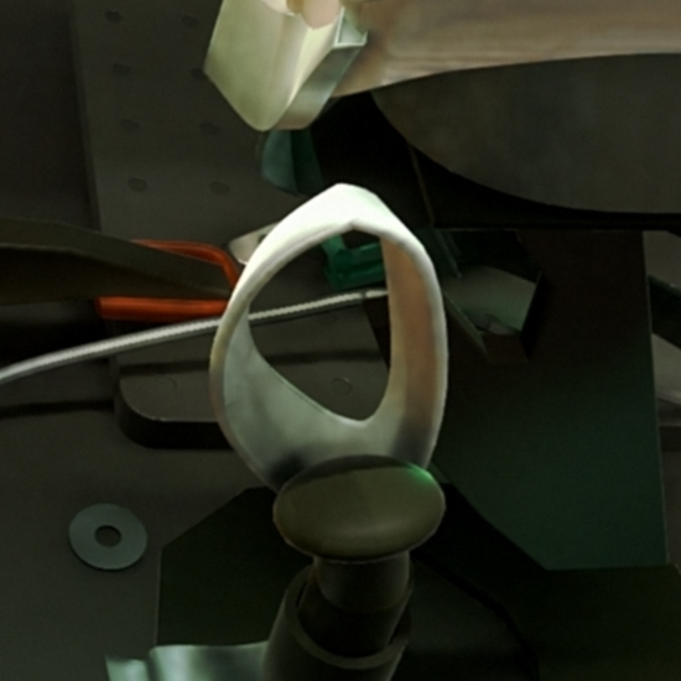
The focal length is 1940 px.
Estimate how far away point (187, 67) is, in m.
0.631
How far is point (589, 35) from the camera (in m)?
0.363
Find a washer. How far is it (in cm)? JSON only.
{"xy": [104, 516], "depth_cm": 52.1}
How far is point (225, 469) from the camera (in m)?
0.543
